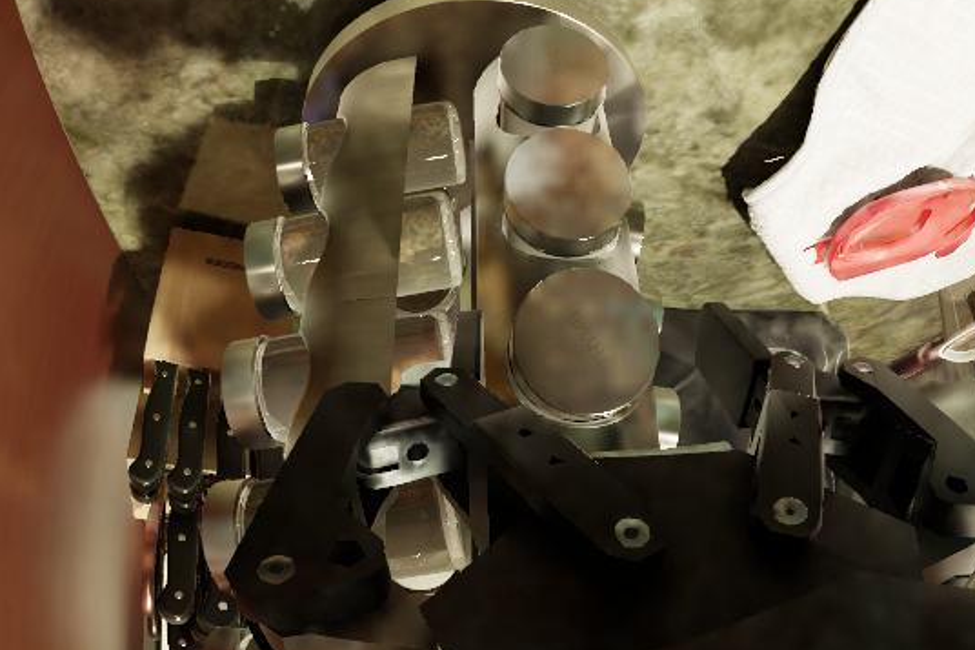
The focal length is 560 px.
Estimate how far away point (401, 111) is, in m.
0.23
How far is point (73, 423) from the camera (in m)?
0.34
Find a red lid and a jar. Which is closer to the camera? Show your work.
Red lid: pixel (892, 226), depth ≈ 38.7 cm
Jar: pixel (282, 359), depth ≈ 19.0 cm
Comparison: 19.0 < 38.7
Closer: jar
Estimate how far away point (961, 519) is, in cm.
6.3
